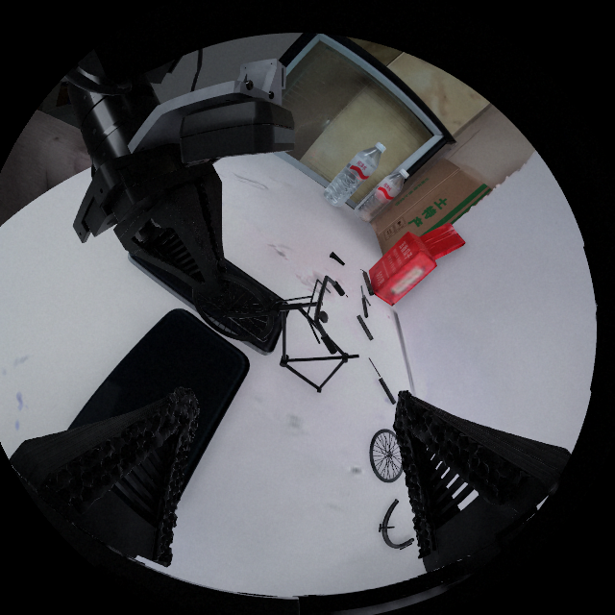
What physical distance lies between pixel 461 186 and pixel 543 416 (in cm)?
56.8

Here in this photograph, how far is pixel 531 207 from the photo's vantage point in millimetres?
226

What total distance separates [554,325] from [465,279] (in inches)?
6.83

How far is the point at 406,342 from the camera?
0.39 m

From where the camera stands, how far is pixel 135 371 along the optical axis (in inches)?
4.67

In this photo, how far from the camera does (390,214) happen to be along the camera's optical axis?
696 millimetres

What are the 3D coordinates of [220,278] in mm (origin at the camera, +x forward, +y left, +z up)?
(144, 57, 19)

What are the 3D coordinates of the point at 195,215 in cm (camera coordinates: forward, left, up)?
(10.9, 6.1, 5.0)

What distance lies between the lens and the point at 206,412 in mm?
135

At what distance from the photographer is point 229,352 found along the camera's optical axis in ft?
0.57

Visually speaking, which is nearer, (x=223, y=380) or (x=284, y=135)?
(x=284, y=135)

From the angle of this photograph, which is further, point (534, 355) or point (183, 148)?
point (534, 355)

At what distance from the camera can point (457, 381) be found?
0.864 ft

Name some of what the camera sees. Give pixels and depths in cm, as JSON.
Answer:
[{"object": "dark curved tube", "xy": [402, 546], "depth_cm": 14.0}, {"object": "red packet", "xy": [387, 278], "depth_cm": 41.4}, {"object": "water bottle", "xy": [365, 163], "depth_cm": 51.7}]

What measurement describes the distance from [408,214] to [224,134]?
2.228ft

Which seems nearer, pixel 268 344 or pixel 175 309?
pixel 175 309

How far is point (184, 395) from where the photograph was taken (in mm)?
80

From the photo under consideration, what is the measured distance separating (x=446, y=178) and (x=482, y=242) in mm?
367
